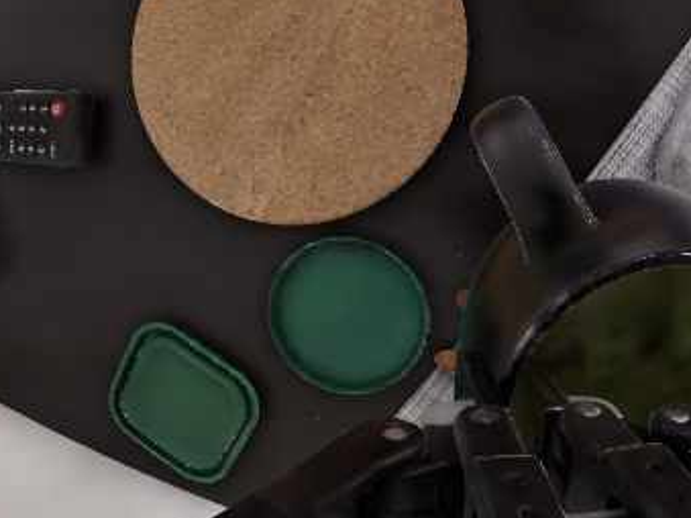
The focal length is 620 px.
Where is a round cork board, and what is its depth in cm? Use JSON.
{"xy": [333, 105], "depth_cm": 30.4}
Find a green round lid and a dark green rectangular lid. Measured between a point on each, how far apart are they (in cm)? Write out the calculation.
Green round lid: at (349, 333), depth ≈ 33.2 cm
Dark green rectangular lid: at (202, 419), depth ≈ 36.1 cm
Difference across the image ≈ 10.9 cm
Depth difference = 36.1 - 33.2 = 2.9 cm
Straight-line distance = √(difference across the image² + depth difference²) = √(10.9² + 2.9²) = 11.3 cm
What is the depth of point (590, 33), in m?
0.282
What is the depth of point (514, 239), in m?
0.175
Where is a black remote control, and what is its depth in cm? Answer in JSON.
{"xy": [37, 135], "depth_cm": 33.0}
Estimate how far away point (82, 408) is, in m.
0.385
